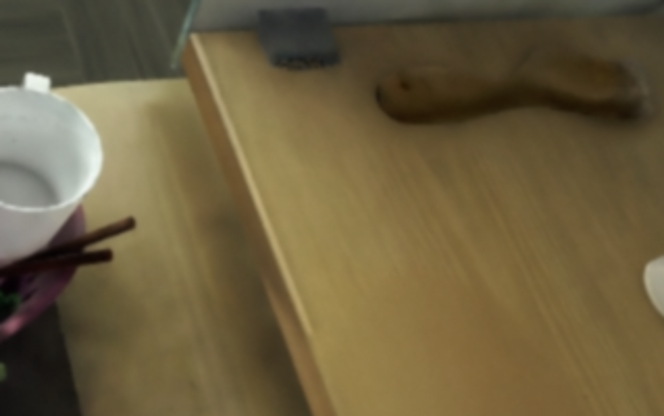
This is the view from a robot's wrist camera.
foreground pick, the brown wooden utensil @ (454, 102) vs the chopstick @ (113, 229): chopstick
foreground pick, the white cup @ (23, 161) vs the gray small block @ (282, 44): white cup
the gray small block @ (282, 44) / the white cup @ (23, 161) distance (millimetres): 184
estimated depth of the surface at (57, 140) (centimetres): 33.3
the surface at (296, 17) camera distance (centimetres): 42.9
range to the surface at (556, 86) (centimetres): 54.6
